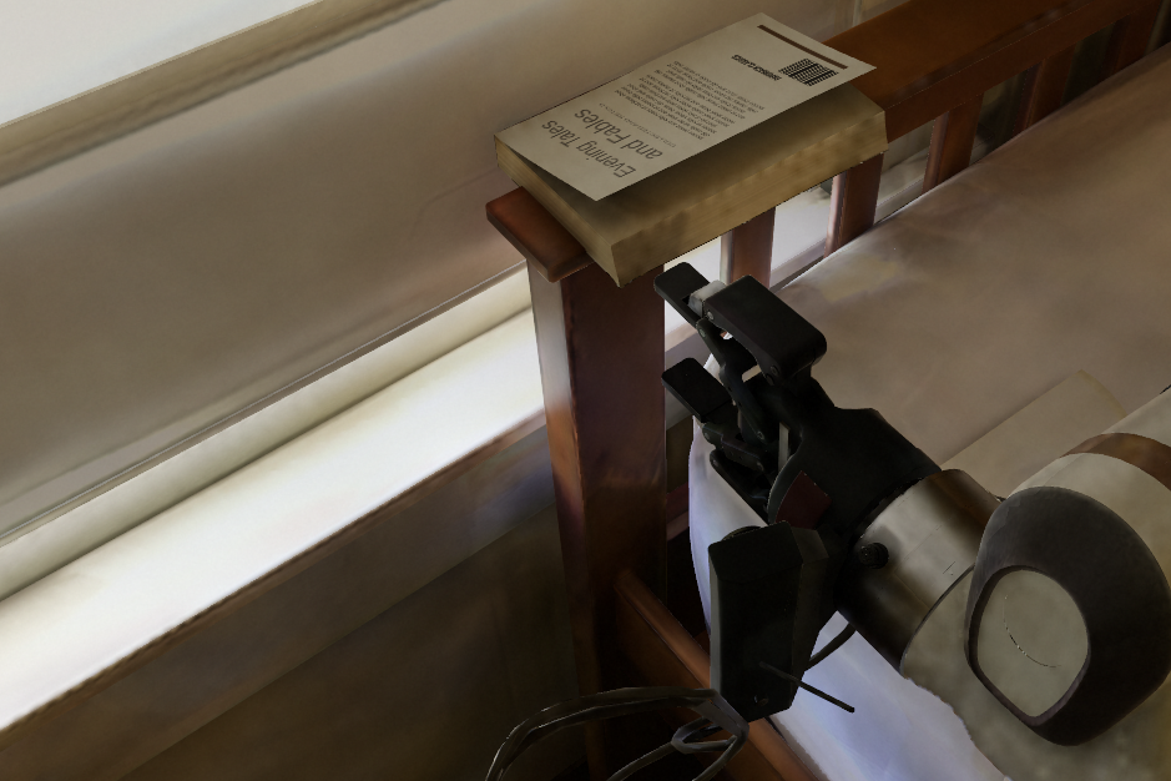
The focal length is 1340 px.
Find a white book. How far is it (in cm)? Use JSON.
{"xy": [695, 174], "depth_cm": 74.5}
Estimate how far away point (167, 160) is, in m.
0.648
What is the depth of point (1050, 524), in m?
0.480
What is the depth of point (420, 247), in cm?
80.2
